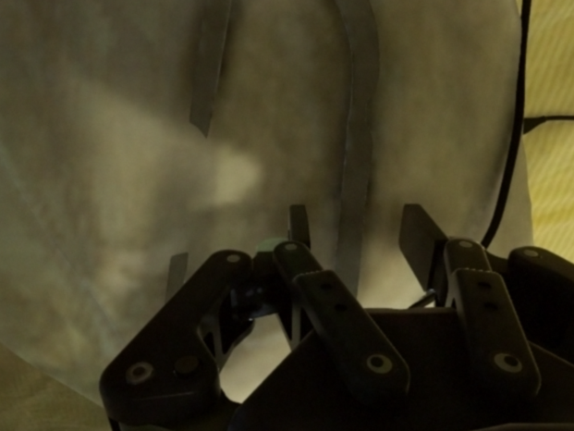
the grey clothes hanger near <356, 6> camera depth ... 136 mm
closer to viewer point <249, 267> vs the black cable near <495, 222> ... point <249, 267>
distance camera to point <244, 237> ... 184 mm
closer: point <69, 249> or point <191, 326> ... point <191, 326>
